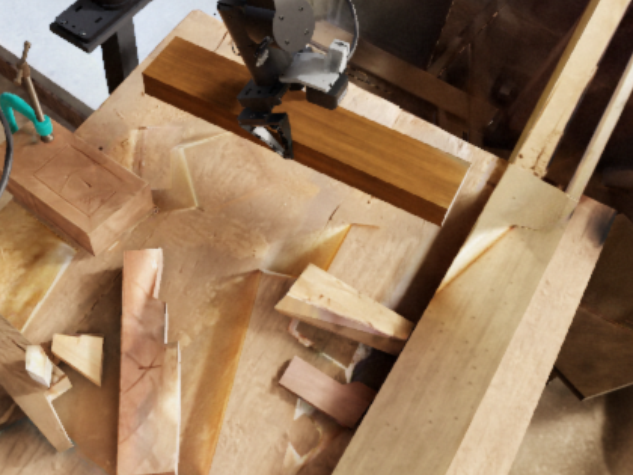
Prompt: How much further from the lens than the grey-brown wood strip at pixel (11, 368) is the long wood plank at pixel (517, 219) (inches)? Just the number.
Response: 6.6

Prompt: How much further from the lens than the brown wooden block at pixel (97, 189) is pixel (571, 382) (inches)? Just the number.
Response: 28.3

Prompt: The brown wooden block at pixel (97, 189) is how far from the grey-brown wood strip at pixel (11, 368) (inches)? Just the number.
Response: 10.2

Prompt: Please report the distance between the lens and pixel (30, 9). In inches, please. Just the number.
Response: 84.9

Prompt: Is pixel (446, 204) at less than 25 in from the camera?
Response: No

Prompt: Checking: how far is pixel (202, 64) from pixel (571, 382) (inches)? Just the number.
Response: 45.9

